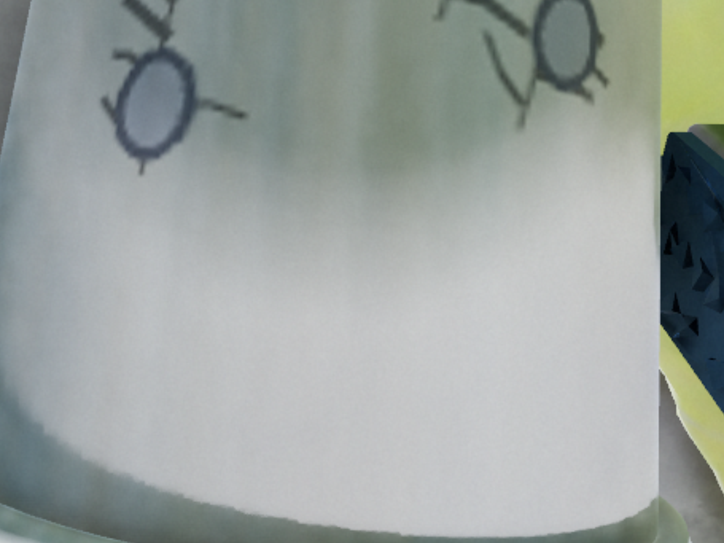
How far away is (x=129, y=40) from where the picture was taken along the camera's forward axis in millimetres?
64

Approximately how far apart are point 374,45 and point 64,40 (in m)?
0.03

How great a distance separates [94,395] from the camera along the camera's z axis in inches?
2.41

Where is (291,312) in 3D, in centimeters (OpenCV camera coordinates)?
(-0.5, 0.3, 5.9)

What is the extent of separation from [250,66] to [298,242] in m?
0.01

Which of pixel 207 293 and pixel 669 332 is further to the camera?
pixel 669 332

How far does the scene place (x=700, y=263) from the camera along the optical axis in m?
0.09

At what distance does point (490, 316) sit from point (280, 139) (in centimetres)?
1.9

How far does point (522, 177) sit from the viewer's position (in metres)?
0.06

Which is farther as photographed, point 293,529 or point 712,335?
point 712,335

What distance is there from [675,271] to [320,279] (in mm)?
48

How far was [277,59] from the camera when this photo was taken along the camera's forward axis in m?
0.06

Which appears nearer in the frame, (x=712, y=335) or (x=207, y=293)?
(x=207, y=293)

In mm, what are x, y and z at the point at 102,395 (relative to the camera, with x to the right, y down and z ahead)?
(-18, 9, 61)

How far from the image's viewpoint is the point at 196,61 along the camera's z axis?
0.203 ft

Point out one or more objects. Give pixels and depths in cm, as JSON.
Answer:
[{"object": "paper cup", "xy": [282, 117], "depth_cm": 6.0}]

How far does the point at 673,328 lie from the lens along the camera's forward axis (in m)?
0.09

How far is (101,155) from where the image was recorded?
0.06 metres
